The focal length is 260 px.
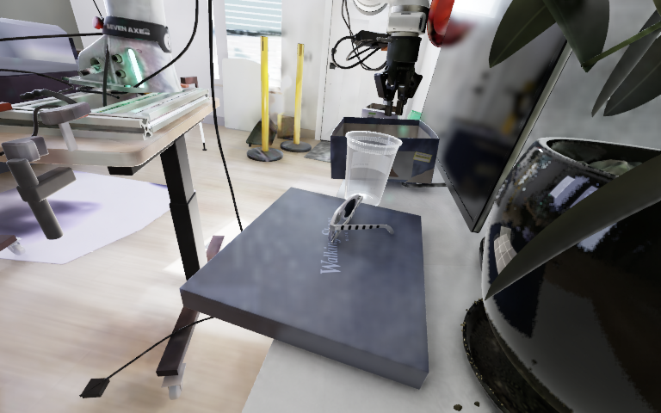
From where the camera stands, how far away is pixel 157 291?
1.058 metres

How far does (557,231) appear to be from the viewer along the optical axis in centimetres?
9.1

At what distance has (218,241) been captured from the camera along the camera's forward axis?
120.6 cm

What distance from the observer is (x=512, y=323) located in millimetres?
204

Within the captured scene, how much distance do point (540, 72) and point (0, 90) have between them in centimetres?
97.0

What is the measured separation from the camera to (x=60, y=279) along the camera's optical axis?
3.477 feet

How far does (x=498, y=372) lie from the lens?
0.899 ft

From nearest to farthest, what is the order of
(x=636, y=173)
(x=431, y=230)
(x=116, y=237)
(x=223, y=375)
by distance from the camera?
(x=636, y=173) → (x=431, y=230) → (x=223, y=375) → (x=116, y=237)

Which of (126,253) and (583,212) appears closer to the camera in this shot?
(583,212)

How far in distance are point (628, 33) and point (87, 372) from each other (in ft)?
5.156

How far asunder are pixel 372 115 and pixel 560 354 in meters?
0.914

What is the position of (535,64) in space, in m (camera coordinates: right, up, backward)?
(0.298, 0.207, -0.379)

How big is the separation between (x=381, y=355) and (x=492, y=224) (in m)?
0.157

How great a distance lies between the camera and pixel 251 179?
211.2 cm

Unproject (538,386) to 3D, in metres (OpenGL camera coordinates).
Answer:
(0.162, -0.140, -0.203)

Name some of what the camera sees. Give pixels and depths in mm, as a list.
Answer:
- clear plastic tub (365, 152): 506 mm
- yellow barrier post (264, 66): 2243 mm
- white sunglasses (346, 207): 446 mm

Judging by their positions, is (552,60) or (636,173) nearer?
(636,173)

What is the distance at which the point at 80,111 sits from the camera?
426 millimetres
